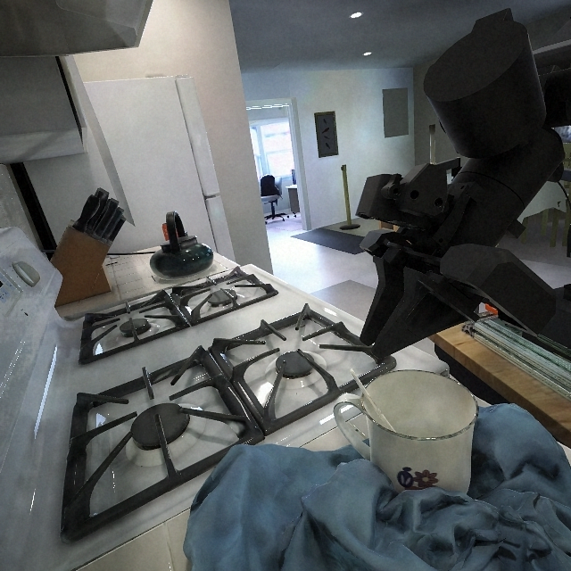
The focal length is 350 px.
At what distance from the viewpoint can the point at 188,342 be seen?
2.320 ft

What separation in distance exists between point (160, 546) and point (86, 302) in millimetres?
857

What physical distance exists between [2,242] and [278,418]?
2.016ft

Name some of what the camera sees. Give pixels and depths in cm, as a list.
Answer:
- green kettle [177, 268]: 105.8 cm
- stove grate [246, 396]: 50.0 cm
- white mug [438, 440]: 24.8 cm

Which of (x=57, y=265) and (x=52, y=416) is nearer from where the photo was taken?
(x=52, y=416)

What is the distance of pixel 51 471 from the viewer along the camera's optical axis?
441 millimetres

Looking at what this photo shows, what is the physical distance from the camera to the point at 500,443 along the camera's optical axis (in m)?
0.293

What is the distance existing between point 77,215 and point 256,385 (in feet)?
4.503

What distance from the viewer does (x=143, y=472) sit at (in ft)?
1.461

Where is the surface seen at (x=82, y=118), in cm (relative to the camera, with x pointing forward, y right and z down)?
(85.4, -50.2, -41.4)

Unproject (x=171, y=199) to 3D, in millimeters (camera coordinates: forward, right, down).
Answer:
(1691, -557, -421)

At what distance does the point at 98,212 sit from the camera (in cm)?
102.7

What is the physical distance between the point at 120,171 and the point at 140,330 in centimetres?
104.7

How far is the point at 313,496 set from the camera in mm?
280

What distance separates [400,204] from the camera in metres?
0.232

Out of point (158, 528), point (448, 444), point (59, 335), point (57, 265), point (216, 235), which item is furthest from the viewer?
point (216, 235)

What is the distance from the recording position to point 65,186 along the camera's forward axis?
1480 millimetres

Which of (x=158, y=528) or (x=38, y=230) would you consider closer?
(x=158, y=528)
